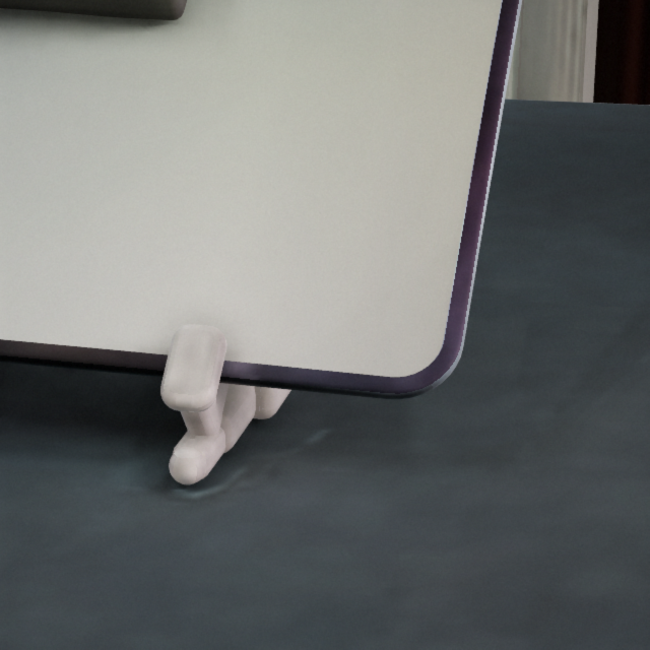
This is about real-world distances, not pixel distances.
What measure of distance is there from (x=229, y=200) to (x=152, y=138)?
0.028 m

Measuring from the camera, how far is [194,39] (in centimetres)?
65.4

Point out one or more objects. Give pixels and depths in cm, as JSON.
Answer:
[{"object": "folding stand", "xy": [228, 414], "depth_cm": 61.8}]

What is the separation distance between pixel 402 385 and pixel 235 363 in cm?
4.0

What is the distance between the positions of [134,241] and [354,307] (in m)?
0.058

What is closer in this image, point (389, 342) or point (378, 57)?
point (389, 342)

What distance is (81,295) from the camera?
2.039 ft

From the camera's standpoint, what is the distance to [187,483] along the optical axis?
1.975 ft

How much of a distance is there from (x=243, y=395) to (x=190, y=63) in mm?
86

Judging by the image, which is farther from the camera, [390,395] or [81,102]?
[81,102]

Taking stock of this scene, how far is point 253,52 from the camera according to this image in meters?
0.650

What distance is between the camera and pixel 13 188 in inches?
25.17

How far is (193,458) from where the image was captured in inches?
23.61

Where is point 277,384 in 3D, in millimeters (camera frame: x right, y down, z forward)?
(-11, 14, 603)

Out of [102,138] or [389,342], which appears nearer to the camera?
[389,342]

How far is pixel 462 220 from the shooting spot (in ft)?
2.025

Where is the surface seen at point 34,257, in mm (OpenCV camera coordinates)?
(-70, -16, 628)

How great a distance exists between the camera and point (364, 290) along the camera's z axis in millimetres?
611
